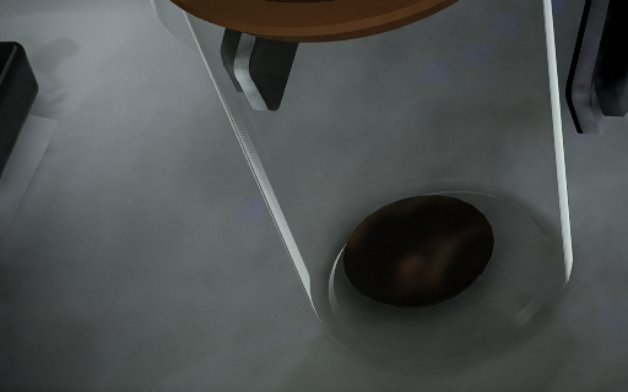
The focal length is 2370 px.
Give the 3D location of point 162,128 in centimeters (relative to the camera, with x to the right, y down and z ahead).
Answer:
(-4.6, -2.1, 71.7)

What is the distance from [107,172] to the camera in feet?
2.324

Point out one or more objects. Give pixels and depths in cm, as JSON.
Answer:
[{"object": "clear container", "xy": [409, 172], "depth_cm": 56.4}]

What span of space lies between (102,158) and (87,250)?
38 mm

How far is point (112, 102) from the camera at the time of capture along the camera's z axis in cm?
73.1

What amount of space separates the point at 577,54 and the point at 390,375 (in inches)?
3.94

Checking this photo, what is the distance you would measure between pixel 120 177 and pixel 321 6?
192 millimetres

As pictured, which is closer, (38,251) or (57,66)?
(38,251)

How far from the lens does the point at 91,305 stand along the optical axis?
0.670 m

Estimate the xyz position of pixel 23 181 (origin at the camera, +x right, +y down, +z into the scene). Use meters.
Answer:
(-0.087, -0.004, 0.711)

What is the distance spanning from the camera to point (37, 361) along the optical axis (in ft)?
2.159

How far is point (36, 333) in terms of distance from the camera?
0.666 m

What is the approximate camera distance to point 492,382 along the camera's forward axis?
2.027 ft

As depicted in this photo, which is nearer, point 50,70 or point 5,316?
point 5,316

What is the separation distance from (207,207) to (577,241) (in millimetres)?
111

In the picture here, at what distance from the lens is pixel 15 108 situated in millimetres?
720

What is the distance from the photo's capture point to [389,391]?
0.623 meters
